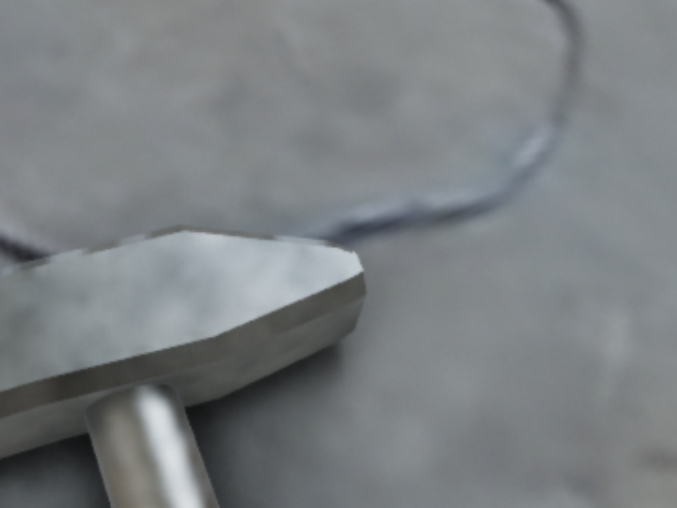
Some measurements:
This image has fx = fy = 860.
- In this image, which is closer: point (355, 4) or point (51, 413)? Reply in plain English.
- Between point (355, 4) and point (51, 413), the lens is nearest to point (51, 413).
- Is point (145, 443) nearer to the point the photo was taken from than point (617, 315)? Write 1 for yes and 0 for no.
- 1
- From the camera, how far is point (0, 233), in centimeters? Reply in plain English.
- Measured from the camera, point (0, 233) is 16.6 cm away.
